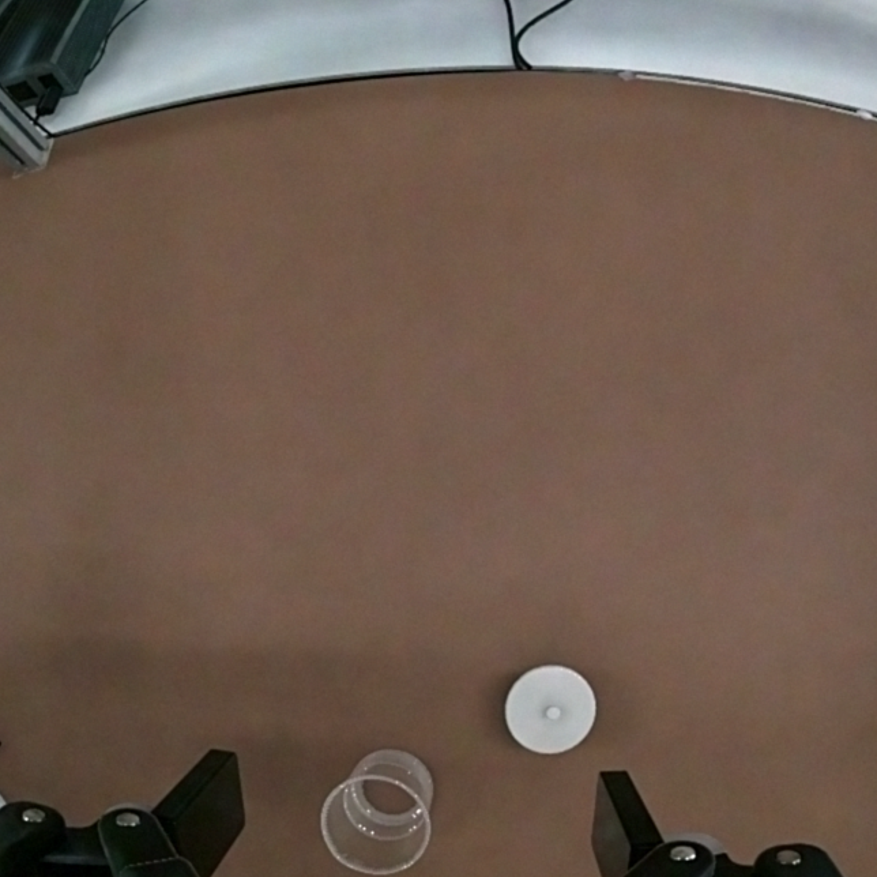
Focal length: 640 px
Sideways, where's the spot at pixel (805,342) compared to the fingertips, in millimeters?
right by 258
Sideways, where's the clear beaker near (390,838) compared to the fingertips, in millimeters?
left by 35
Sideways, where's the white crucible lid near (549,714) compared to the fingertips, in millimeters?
right by 56
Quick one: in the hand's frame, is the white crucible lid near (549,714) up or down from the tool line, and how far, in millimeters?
down by 46
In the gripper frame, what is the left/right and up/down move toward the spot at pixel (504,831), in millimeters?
right by 35, down by 141
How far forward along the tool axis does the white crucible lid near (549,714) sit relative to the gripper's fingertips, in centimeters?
18.2
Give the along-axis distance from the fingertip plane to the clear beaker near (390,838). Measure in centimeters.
18.8
